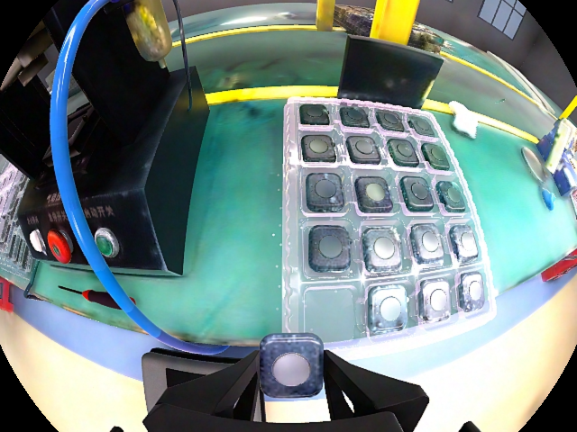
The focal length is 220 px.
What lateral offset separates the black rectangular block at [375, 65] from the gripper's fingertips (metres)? right 0.114 metres
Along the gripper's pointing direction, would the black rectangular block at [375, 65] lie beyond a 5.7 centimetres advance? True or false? true
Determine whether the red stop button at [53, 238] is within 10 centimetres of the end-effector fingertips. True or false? false
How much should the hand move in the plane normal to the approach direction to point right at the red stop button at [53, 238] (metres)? left 0.237 metres, up 0.065 metres
